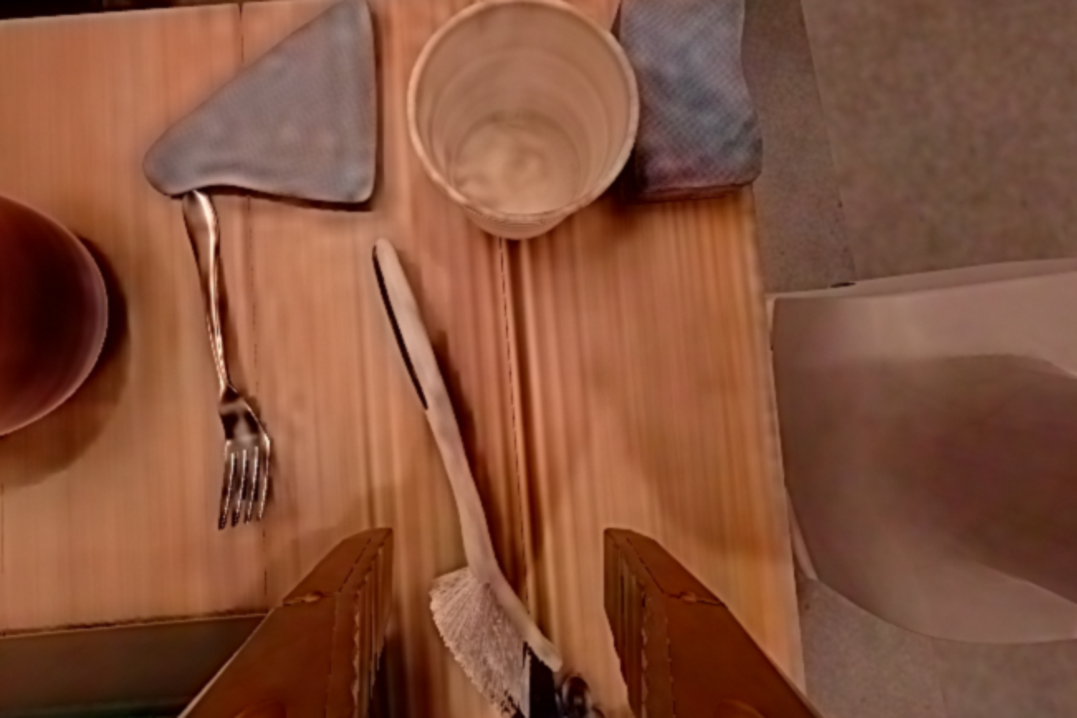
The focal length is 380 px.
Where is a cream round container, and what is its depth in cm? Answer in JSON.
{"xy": [558, 106], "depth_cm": 20.7}
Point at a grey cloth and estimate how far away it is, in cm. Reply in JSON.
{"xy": [285, 149], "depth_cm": 21.7}
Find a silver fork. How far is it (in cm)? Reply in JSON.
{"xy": [248, 445], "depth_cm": 21.6}
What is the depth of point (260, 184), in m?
0.21
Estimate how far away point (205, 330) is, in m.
0.22
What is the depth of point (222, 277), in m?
0.22
